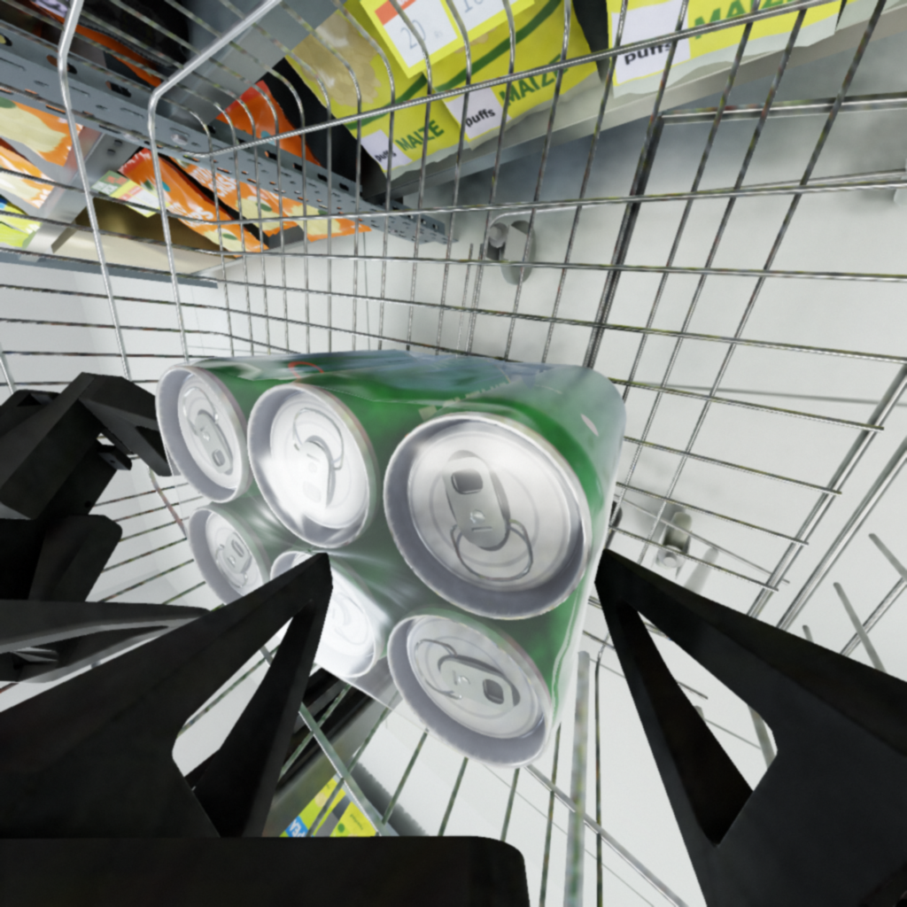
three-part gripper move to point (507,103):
Right by 2.3 centimetres, up by 17.2 centimetres, forward by 13.8 centimetres
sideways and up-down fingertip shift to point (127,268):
Left by 25.3 centimetres, up by 10.4 centimetres
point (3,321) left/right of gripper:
Left
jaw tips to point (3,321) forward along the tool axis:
15.8 centimetres
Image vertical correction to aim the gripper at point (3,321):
Up
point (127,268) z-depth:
26.3 centimetres
